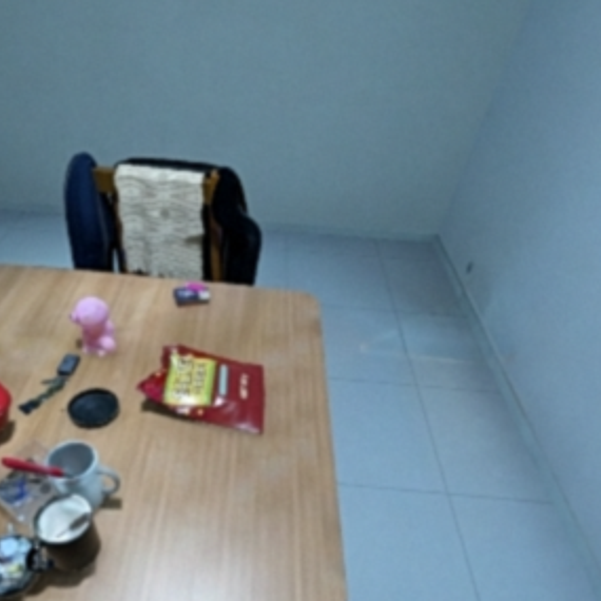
Relative to the camera, the red snack bag at (235, 399) sits at a depth of 86.7 cm.
The spot at pixel (72, 308) sits 108.0 cm from the camera.
The spot at pixel (209, 190) has a depth from the camera of 137.2 cm.
Of the spot at pixel (254, 401) and the black mug at (47, 517), the more distant from the viewpoint is the spot at pixel (254, 401).
The front-to-back separation from the spot at pixel (89, 378) back to the spot at pixel (254, 235) is 53.9 cm.
In this image, the depth of the spot at pixel (237, 559) is roughly 61.5 cm.
